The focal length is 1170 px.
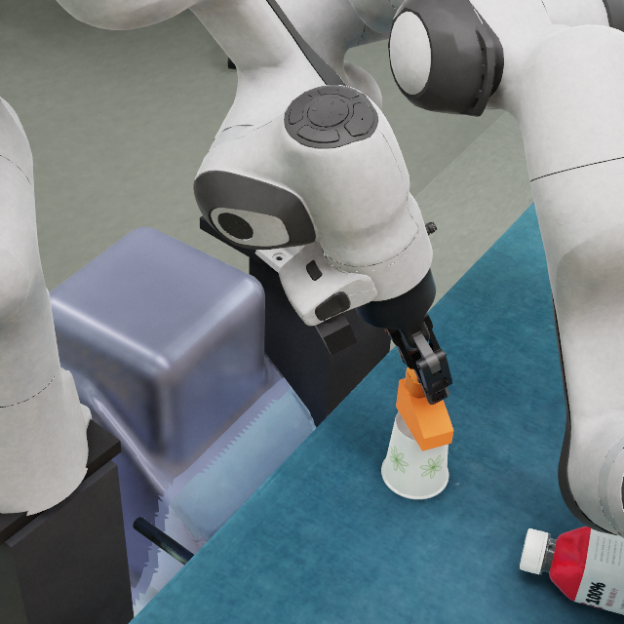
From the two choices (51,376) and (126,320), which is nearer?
(51,376)

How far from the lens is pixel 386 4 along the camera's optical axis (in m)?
1.092

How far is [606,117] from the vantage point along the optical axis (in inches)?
34.31

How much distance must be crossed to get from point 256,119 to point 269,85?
4.1cm

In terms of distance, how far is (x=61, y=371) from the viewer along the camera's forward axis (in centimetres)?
117.1

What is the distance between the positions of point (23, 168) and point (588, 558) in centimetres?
61.5

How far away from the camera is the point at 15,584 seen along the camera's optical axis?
1.188 metres

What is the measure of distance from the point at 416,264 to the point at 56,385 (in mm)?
371

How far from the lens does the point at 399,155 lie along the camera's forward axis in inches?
36.04

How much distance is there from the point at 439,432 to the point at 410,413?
0.111 feet

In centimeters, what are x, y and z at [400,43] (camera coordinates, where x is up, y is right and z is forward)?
(21.9, 7.2, 95.4)

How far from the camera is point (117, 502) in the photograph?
4.118ft

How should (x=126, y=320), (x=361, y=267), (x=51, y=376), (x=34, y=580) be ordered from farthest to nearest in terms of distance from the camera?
(x=126, y=320) > (x=34, y=580) > (x=51, y=376) > (x=361, y=267)

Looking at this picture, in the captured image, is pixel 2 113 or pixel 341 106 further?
pixel 2 113

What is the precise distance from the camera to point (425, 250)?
3.224 feet

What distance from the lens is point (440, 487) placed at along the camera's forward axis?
1.205 meters

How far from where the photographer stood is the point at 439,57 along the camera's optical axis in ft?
3.043

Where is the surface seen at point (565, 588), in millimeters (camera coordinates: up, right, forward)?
(-259, 238, 1099)

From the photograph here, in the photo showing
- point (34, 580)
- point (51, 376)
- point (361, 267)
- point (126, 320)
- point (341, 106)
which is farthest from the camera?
point (126, 320)

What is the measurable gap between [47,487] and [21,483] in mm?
27

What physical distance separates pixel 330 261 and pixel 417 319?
0.100 m

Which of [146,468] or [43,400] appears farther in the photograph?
[146,468]

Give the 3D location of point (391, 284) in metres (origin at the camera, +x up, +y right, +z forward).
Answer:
(0.023, 0.066, 0.974)
